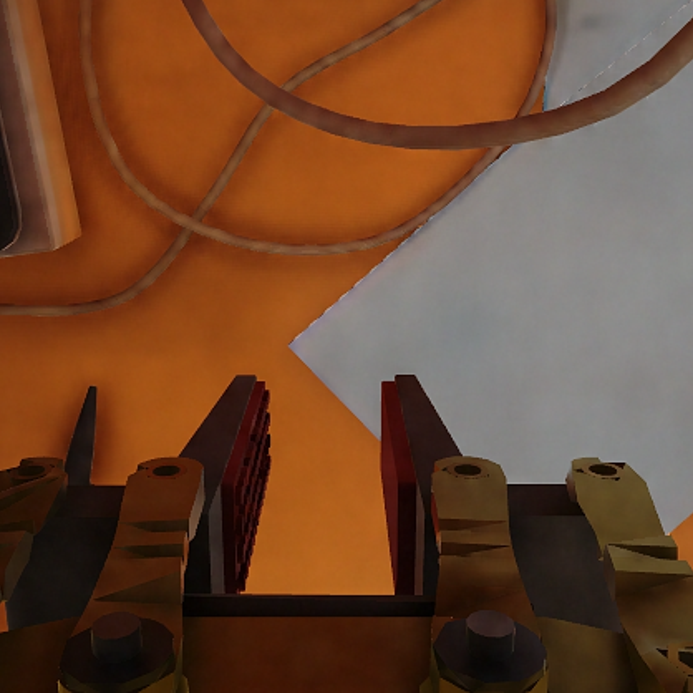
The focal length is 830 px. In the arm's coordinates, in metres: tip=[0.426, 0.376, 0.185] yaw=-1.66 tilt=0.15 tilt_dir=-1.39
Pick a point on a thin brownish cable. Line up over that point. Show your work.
Thin brownish cable: pixel (277, 246)
Spot straight below the gripper: (292, 345)
Error right in the image ≈ -0.005 m
Error up in the image ≈ 0.033 m
Image right, in the arm's axes = (cos(yaw), sin(yaw)) = (cos(-1.66), sin(-1.66)) = (-0.089, -0.996)
Image up, in the arm's axes = (-sin(yaw), cos(yaw)) = (0.996, -0.089)
Move = error right × image right + error up × image up = -0.005 × (-0.089, -0.996) + 0.033 × (0.996, -0.089) = (0.033, 0.002) m
Target = tip + move = (0.426, 0.376) + (0.033, 0.002) = (0.459, 0.378) m
Length of the move = √(0.033² + 0.002²) = 0.033 m
Lined up already (within 0.02 m)? 0.033 ≥ 0.02, so no
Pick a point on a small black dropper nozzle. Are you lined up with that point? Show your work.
Small black dropper nozzle: pixel (83, 430)
Spot straight below the gripper: (292, 345)
Error right in the image ≈ -0.067 m
Error up in the image ≈ -0.024 m
Image right, in the arm's axes = (cos(yaw), sin(yaw)) = (cos(-1.66), sin(-1.66)) = (-0.089, -0.996)
Image up, in the arm's axes = (-sin(yaw), cos(yaw)) = (0.996, -0.089)
Move = error right × image right + error up × image up = -0.067 × (-0.089, -0.996) + (-0.024) × (0.996, -0.089) = (-0.018, 0.069) m
Target = tip + move = (0.426, 0.376) + (-0.018, 0.069) = (0.408, 0.445) m
Length of the move = √((-0.018)² + 0.069²) = 0.071 m
Lined up (within 0.02 m)? 0.071 ≥ 0.02, so no
